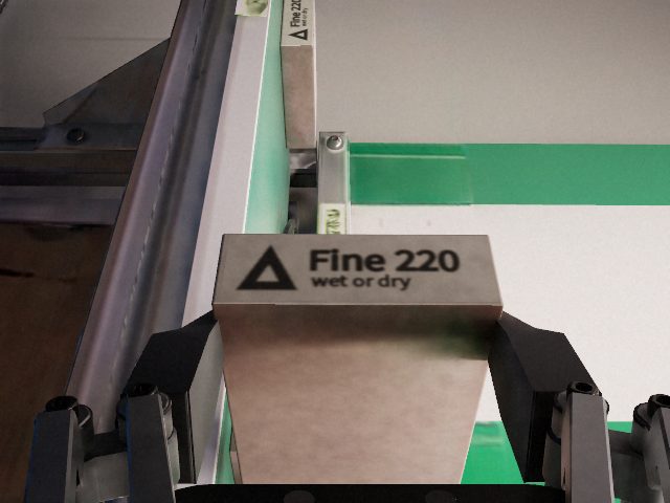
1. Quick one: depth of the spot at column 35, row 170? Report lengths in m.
0.684
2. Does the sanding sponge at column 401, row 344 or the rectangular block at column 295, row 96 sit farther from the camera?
rectangular block
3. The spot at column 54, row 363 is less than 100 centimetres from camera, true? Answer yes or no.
yes
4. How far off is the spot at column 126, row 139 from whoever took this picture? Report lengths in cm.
67.5
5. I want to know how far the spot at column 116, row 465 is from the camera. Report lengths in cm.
13.1
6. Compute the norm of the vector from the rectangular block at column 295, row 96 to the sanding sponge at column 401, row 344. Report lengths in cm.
41.8
